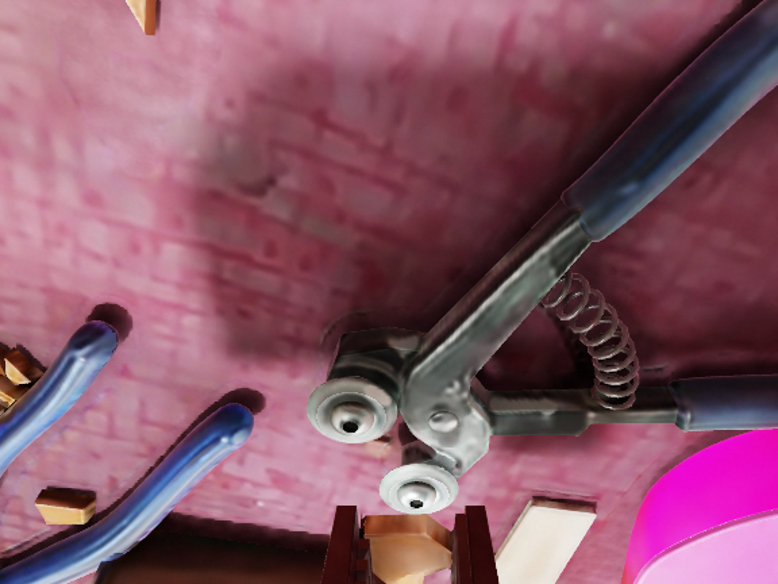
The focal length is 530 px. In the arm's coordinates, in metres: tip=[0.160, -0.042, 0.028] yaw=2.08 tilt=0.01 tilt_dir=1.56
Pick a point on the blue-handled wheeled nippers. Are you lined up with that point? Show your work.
Blue-handled wheeled nippers: pixel (630, 172)
Going straight down, the gripper lands at: (411, 423)
Gap right in the picture: about 0.041 m
Gap up in the picture: about 0.068 m
Picture right, in the arm's axes = (cos(yaw), sin(yaw)) = (cos(2.08), sin(2.08)) = (-0.487, 0.873)
Picture up, in the arm's axes = (-sin(yaw), cos(yaw)) = (-0.873, -0.487)
Move = gap right * picture right + gap up * picture up = 0.041 * (-0.487, 0.873) + 0.068 * (-0.873, -0.487) = (-0.079, 0.003) m
Target = tip + move = (0.160, -0.042) + (-0.079, 0.003) = (0.081, -0.039) m
Length of the move = sqrt((-0.079)^2 + 0.003^2) = 0.079 m
Lined up (within 0.02 m)? 0.079 >= 0.02, so no
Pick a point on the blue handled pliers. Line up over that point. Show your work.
Blue handled pliers: pixel (65, 391)
Going straight down, the gripper lands at: (411, 423)
Gap right in the picture: about -0.083 m
Gap up in the picture: about 0.013 m
Picture right, in the arm's axes = (cos(yaw), sin(yaw)) = (cos(2.08), sin(2.08)) = (-0.487, 0.873)
Picture up, in the arm's axes = (-sin(yaw), cos(yaw)) = (-0.873, -0.487)
Move = gap right * picture right + gap up * picture up = -0.083 * (-0.487, 0.873) + 0.013 * (-0.873, -0.487) = (0.029, -0.079) m
Target = tip + move = (0.160, -0.042) + (0.029, -0.079) = (0.189, -0.121) m
Length of the move = sqrt(0.029^2 + (-0.079)^2) = 0.084 m
Already lined up (within 0.02 m)? 0.084 >= 0.02, so no
